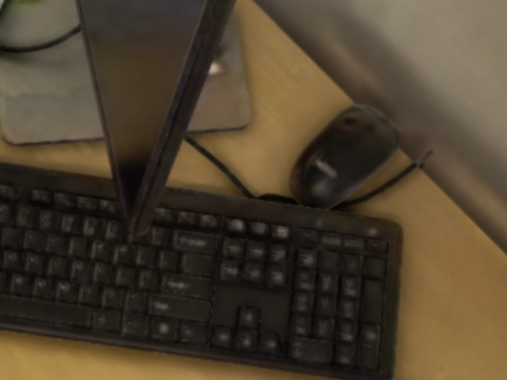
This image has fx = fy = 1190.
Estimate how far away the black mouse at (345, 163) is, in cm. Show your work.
Physical size: about 5.9 cm
Endpoints: (316, 134), (364, 182)
Size in pixels = sqrt((364 - 316)^2 + (182 - 134)^2) = 68 px
Depth = focal length * physical size / size in pixels = 1190 * 5.9 / 68 = 103.2 cm
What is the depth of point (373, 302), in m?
0.98
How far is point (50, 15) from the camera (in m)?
1.09
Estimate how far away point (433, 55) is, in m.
1.07
